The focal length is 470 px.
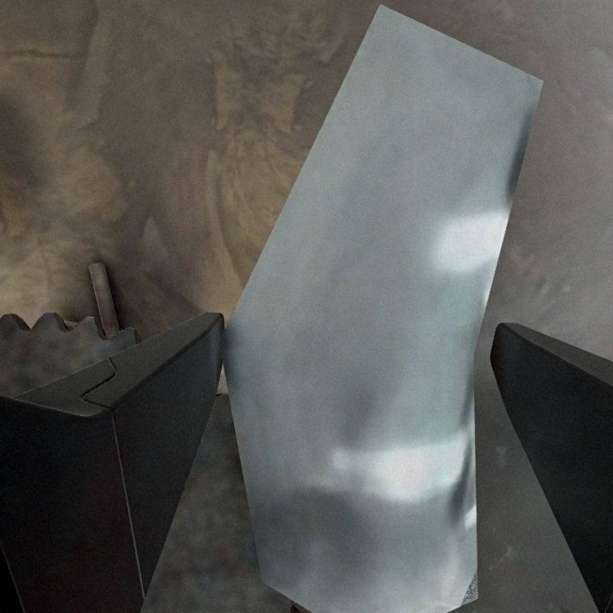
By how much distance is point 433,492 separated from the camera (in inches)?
4.05

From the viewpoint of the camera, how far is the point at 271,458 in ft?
0.332

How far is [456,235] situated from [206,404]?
6.8 cm

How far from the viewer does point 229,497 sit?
0.496ft

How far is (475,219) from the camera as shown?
4.34 inches

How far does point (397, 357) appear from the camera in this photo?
0.105 m

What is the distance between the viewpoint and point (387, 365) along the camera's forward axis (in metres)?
0.104

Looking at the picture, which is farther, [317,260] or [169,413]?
[317,260]

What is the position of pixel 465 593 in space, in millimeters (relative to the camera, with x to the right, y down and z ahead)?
(36, 65, 107)

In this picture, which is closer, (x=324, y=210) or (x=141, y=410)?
(x=141, y=410)

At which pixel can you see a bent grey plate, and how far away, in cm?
(380,376), 10.4 cm

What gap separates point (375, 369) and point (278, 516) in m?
0.038

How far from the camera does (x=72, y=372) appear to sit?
152 millimetres

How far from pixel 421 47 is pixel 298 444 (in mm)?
98

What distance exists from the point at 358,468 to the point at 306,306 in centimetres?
3.7

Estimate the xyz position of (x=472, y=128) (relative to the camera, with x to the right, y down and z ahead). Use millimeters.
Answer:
(40, -42, 112)

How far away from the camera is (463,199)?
0.360 feet
